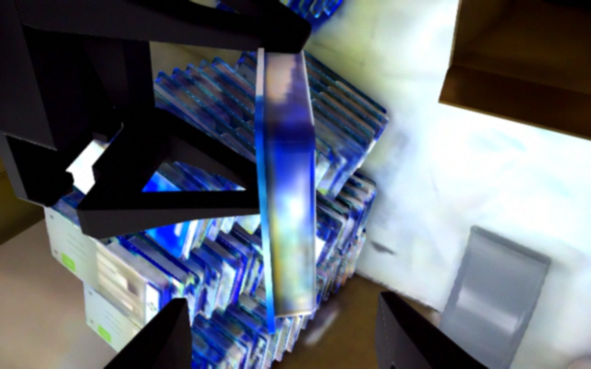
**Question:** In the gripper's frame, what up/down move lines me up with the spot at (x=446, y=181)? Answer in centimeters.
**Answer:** The gripper's vertical error to the spot at (x=446, y=181), expressed in its own frame, is 17.8 cm down.

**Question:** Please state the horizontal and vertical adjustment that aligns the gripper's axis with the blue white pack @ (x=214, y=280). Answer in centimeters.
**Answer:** Move the gripper 5.1 cm left and 21.5 cm down.

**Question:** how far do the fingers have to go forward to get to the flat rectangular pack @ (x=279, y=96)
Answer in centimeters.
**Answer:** 4.6 cm forward.

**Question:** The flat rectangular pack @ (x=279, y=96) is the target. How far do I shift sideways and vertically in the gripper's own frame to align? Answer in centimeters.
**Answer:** It's 0.1 cm right and 3.2 cm up.

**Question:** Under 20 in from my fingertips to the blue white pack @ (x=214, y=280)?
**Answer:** Yes.

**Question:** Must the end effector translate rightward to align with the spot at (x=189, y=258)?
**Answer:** No.

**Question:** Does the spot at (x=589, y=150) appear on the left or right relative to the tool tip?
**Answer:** Confirmed: right.

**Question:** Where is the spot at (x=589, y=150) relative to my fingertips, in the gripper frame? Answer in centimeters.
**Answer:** Using the gripper's own axes, the move from the fingertips to the spot at (x=589, y=150) is 26.0 cm right, 11.4 cm down and 30.7 cm forward.

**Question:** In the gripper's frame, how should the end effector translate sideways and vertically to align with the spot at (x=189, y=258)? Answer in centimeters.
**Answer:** The sideways and vertical offset from the gripper's axis to the spot at (x=189, y=258) is 7.2 cm left and 19.9 cm down.

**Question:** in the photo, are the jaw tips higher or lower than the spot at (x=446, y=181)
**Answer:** The jaw tips are lower in the photo.

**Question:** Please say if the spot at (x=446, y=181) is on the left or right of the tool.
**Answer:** Going by the photo, right.

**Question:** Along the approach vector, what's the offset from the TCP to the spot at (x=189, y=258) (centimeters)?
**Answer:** That'd be 29.1 cm.

